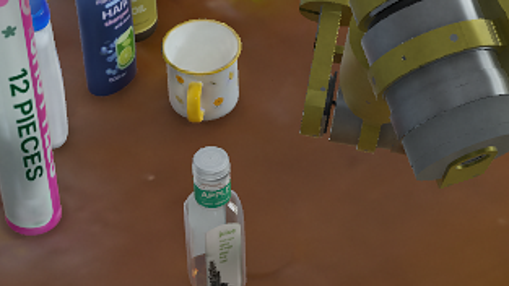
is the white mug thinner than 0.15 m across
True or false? True.
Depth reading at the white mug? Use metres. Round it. 2.1 m.
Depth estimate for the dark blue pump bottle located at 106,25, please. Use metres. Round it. 2.1 m.
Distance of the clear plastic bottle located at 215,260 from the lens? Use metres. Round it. 1.9 m.
